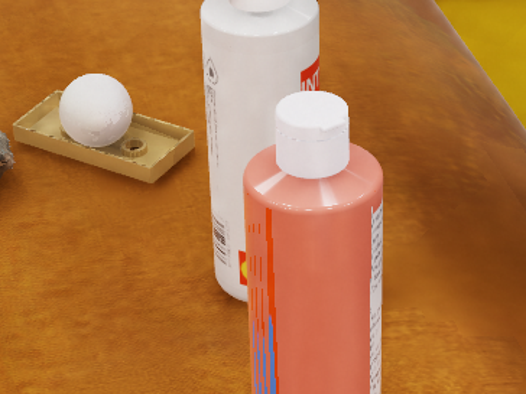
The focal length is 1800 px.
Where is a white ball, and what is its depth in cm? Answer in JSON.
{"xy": [83, 113], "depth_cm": 90.0}
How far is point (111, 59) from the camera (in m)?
1.000
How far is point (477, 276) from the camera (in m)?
0.847
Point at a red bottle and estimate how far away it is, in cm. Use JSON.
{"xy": [301, 306], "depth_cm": 65.6}
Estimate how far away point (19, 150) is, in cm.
93.1
